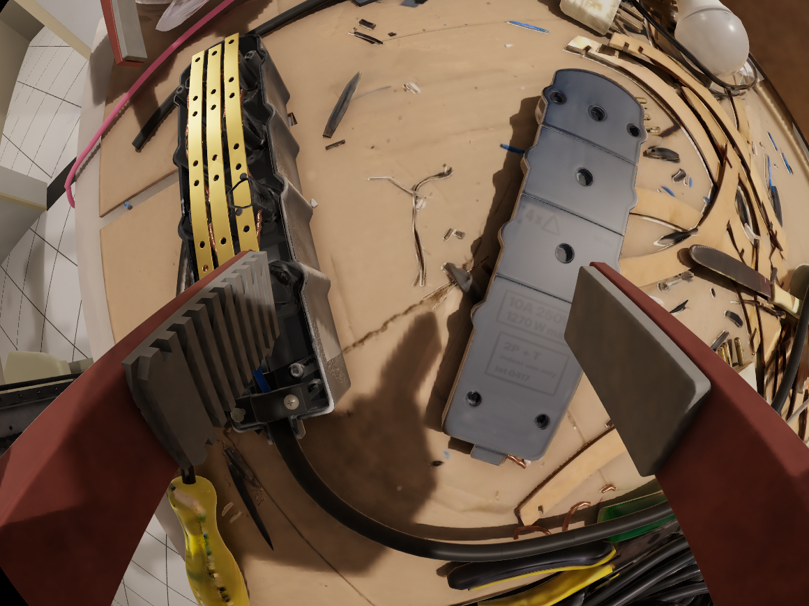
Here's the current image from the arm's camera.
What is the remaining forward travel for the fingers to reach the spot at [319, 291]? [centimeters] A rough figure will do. 6 cm
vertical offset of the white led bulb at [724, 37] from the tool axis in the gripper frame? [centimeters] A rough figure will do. up 12 cm
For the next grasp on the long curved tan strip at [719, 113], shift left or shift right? right
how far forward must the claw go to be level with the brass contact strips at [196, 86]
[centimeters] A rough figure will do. 7 cm
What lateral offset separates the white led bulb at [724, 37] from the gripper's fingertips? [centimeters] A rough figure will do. right 18 cm
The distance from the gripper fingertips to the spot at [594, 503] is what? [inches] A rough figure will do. 6 in
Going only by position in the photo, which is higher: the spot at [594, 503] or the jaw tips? the jaw tips
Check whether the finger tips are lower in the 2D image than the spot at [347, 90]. yes
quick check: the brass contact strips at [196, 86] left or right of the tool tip left
